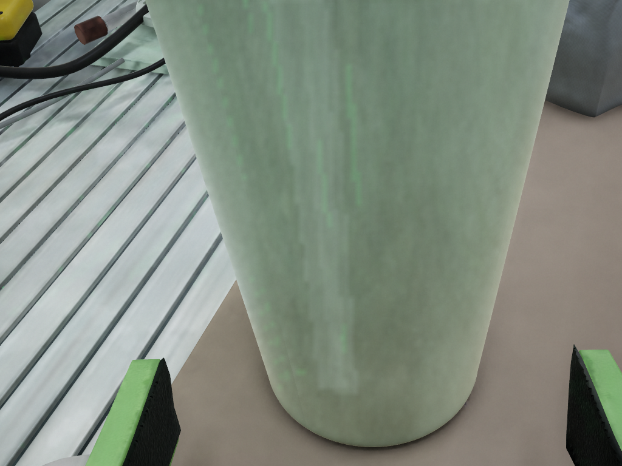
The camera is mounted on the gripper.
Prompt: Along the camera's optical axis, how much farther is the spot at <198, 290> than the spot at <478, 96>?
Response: I'd say 33.5 centimetres.

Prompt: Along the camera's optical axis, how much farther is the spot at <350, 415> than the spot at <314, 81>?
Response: I'd say 7.6 centimetres.

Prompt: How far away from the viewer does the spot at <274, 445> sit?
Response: Estimated at 20.7 centimetres.

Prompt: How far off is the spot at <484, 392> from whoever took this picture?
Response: The camera is 21.4 centimetres from the spot at <484, 392>.

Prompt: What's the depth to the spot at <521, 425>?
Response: 20.5 centimetres, roughly.

